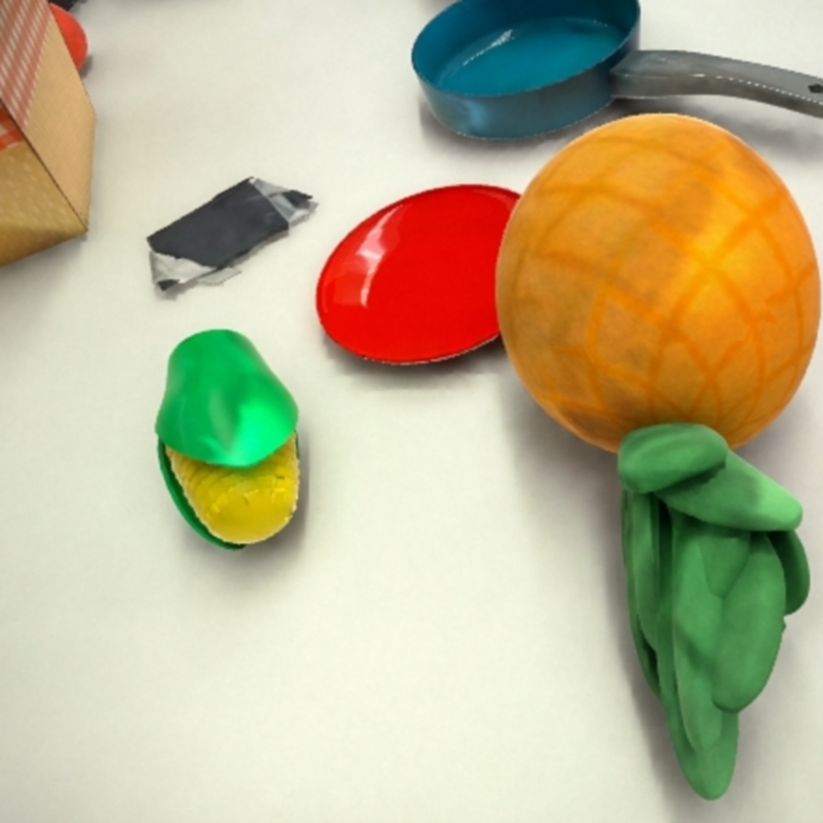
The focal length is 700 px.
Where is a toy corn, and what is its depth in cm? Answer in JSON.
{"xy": [237, 479], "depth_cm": 19.8}
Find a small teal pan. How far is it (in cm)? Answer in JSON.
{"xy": [585, 43], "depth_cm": 36.9}
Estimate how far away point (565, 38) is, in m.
0.377
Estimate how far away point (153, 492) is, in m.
0.246
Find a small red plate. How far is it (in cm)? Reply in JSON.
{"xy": [418, 272], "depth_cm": 28.5}
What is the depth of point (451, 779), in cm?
17.0
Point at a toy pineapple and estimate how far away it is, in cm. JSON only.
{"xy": [678, 239], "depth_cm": 15.8}
